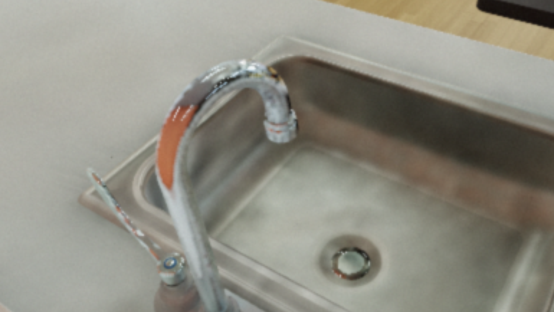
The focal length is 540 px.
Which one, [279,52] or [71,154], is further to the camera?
[279,52]

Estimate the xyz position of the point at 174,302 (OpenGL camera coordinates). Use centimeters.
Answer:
(-7.9, -11.4, -44.5)

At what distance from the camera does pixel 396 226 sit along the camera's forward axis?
654 mm

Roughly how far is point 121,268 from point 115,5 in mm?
532

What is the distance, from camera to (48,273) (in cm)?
52.8

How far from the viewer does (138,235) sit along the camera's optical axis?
0.461 m

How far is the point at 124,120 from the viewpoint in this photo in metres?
0.680

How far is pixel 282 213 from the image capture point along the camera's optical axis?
2.265 feet

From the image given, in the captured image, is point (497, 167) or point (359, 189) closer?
point (497, 167)

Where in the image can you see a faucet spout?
(169,138)

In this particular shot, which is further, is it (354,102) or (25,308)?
(354,102)

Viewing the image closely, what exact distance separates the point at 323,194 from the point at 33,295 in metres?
0.342

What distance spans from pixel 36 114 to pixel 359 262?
437 mm

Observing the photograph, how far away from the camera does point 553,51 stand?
6.893 ft

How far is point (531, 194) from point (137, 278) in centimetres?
44.9

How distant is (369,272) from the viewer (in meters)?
0.622

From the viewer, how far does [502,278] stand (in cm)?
58.5

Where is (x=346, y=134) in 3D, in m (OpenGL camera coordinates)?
(0.098, 0.030, -0.758)
